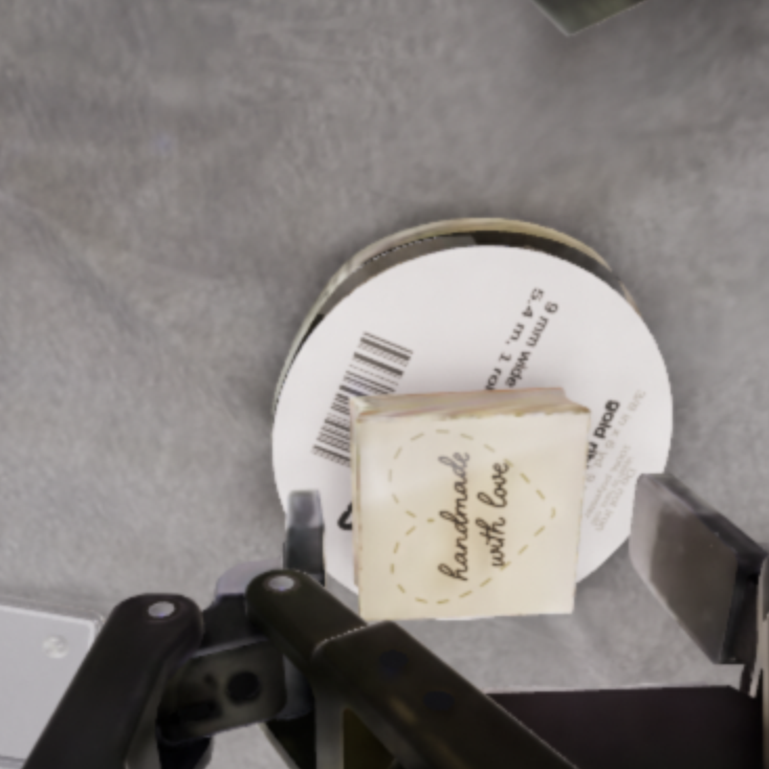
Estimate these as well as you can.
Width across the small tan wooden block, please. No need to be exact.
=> 5cm.
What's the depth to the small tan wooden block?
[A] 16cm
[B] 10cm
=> A
